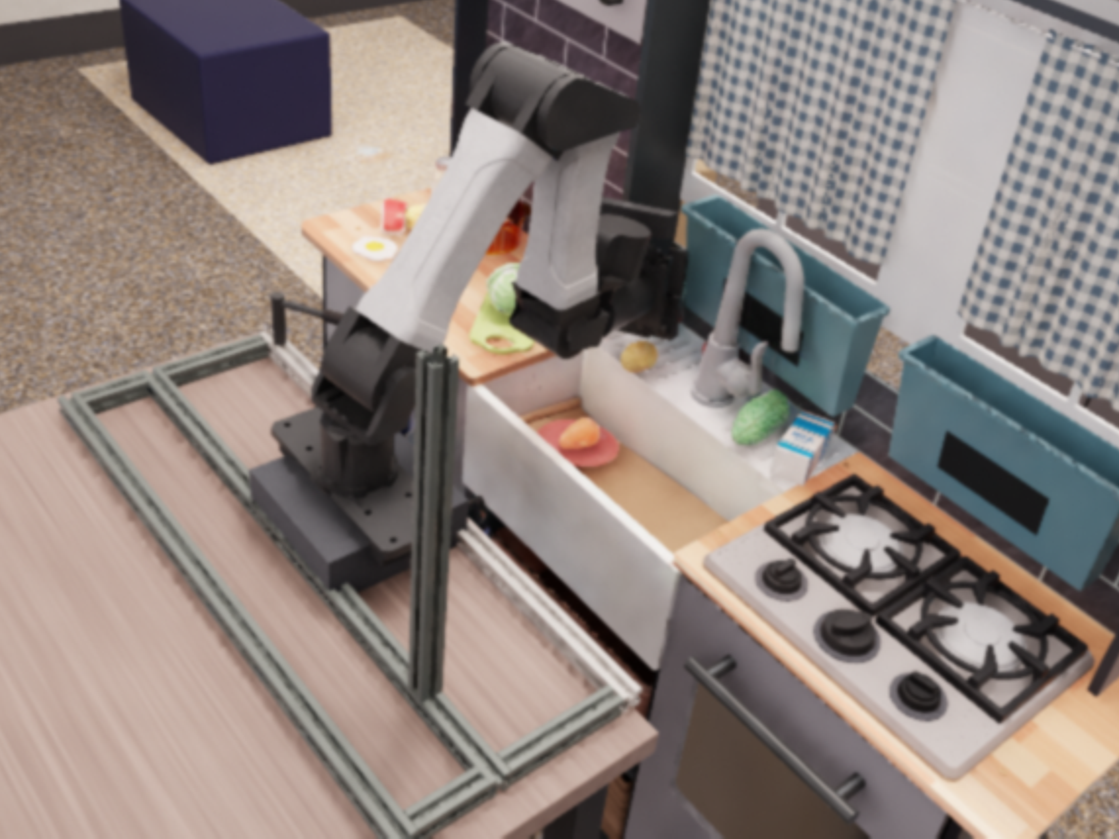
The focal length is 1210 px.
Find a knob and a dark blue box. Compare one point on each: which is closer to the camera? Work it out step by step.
Knob: at (859, 640), depth ~ 104.2 cm
Dark blue box: at (193, 57), depth ~ 260.0 cm
Depths: 104.2 < 260.0
Closer to the camera: knob
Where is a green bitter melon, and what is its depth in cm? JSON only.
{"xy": [761, 418], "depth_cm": 126.4}
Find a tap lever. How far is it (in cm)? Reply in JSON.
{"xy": [751, 387], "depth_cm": 128.5}
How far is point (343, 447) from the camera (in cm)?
102.1
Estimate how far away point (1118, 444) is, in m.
1.05
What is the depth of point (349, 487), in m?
1.04
